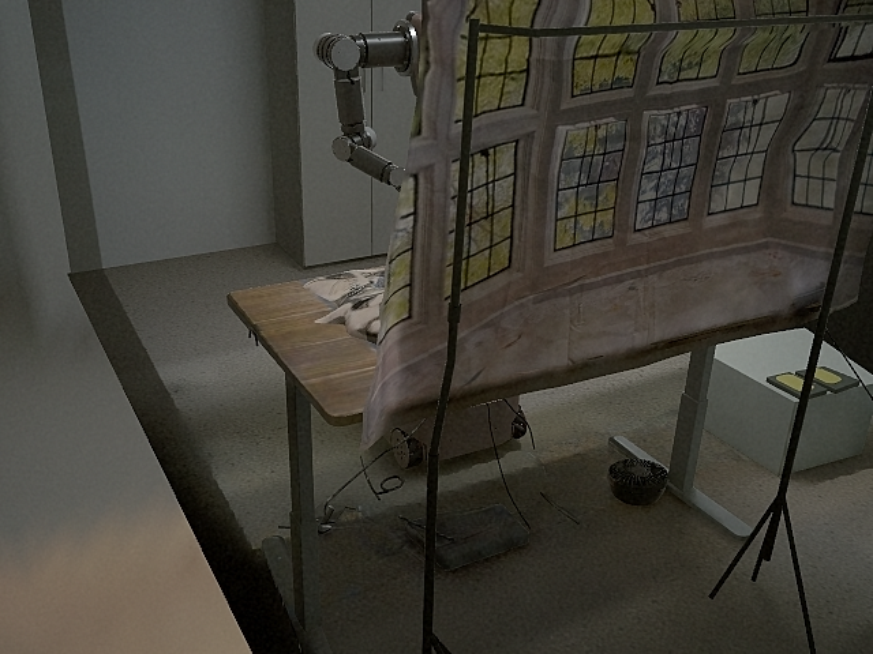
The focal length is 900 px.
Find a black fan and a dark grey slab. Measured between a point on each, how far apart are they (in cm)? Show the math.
Black fan: at (641, 489), depth ≈ 301.3 cm
Dark grey slab: at (472, 532), depth ≈ 283.2 cm
Offset in the image plane ≈ 58.3 cm
Depth offset = 301.3 - 283.2 = 18.1 cm
Distance = √(offset in the image plane² + depth offset²) = √(58.3² + 18.1²) = 61.0 cm
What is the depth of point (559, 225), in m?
1.951
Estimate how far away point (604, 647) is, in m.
2.476
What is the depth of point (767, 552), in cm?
266.0
